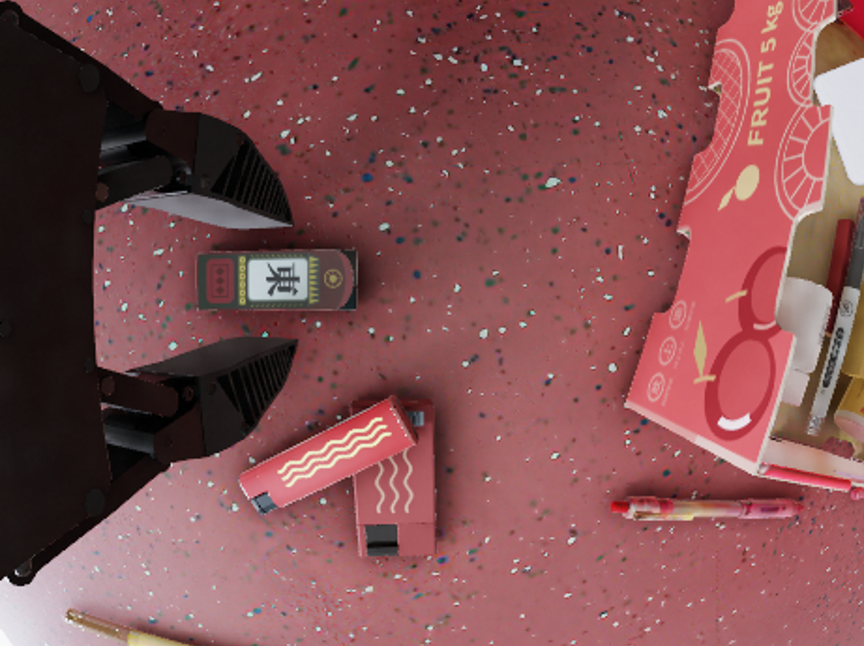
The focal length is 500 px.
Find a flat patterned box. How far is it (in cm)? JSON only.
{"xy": [229, 285], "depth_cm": 17.7}
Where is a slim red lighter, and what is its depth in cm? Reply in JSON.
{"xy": [364, 433], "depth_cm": 18.1}
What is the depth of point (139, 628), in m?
0.188
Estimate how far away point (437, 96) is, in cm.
19.7
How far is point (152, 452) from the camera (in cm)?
9.5
